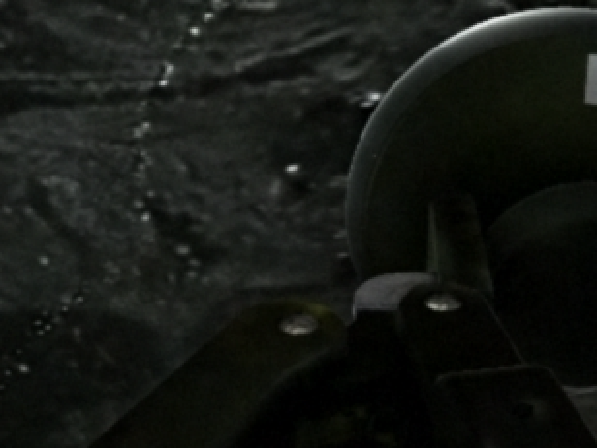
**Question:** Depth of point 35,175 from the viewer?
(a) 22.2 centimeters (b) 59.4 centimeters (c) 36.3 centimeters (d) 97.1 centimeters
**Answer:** (a) 22.2 centimeters

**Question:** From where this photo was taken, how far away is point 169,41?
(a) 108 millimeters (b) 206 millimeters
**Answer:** (b) 206 millimeters

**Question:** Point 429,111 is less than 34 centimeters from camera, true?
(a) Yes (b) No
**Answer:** (a) Yes

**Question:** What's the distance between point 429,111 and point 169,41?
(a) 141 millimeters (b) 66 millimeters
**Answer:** (b) 66 millimeters

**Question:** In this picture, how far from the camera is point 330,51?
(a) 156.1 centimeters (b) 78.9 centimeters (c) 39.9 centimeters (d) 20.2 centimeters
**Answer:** (d) 20.2 centimeters

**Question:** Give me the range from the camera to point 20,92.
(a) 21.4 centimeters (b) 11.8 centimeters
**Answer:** (a) 21.4 centimeters

